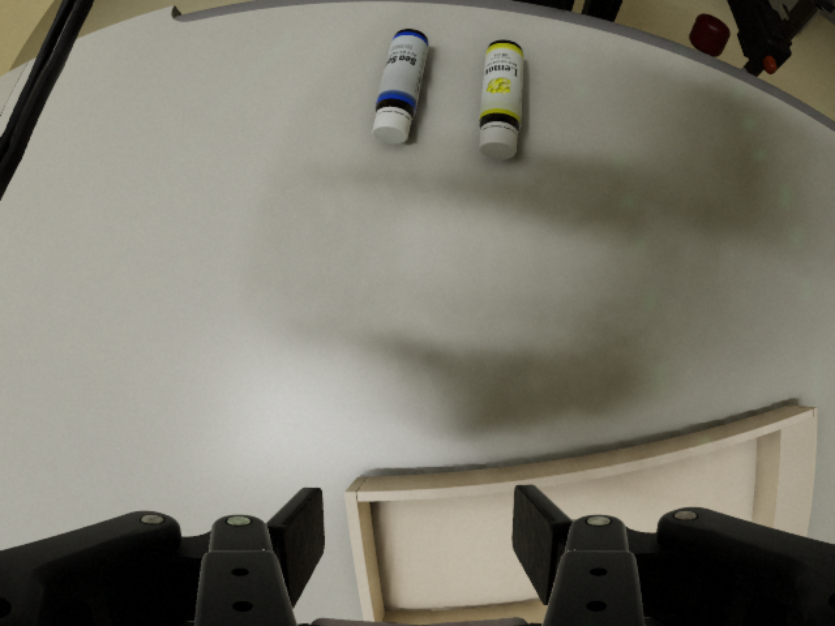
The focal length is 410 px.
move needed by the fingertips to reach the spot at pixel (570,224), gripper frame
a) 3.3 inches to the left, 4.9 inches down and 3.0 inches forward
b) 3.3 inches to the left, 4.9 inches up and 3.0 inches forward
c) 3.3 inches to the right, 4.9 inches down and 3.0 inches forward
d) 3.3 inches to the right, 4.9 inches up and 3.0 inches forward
d
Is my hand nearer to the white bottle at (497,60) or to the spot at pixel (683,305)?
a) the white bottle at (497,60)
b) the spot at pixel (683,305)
b
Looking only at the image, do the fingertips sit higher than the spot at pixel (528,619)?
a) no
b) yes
b
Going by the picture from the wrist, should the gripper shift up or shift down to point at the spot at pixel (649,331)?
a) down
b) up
b
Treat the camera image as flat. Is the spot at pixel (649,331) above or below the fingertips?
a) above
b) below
a
